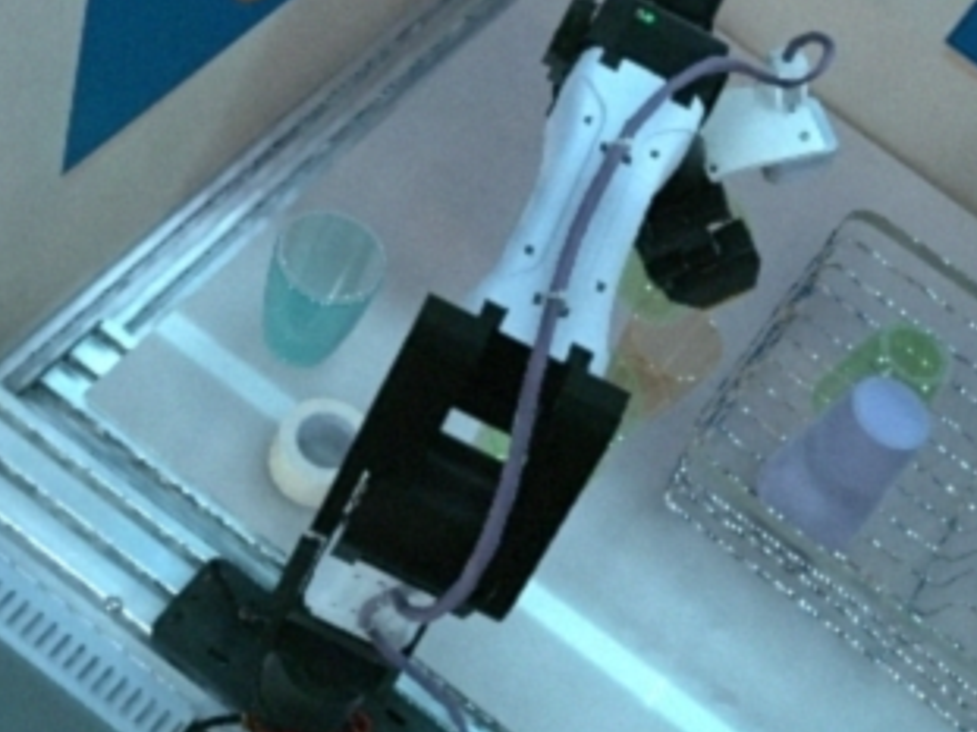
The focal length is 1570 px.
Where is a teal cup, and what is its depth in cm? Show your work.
Position in the image: (290, 328)
Edges: (264, 290), (354, 329)
Apparent size = sqrt((354 - 264)**2 + (329 - 290)**2) = 98 px
Physical size ~ 6.7 cm
Depth = focal length * physical size / apparent size = 1570 * 6.7 / 98 = 107.3 cm
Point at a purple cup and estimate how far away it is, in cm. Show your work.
Position in the image: (878, 428)
Edges: (807, 424), (892, 487)
Apparent size = sqrt((892 - 807)**2 + (487 - 424)**2) = 106 px
Physical size ~ 7.3 cm
Depth = focal length * physical size / apparent size = 1570 * 7.3 / 106 = 108.1 cm
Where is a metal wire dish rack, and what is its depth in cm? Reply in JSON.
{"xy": [878, 595], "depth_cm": 104.8}
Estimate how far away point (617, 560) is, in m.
1.126
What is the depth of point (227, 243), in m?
1.183
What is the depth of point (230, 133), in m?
1.225
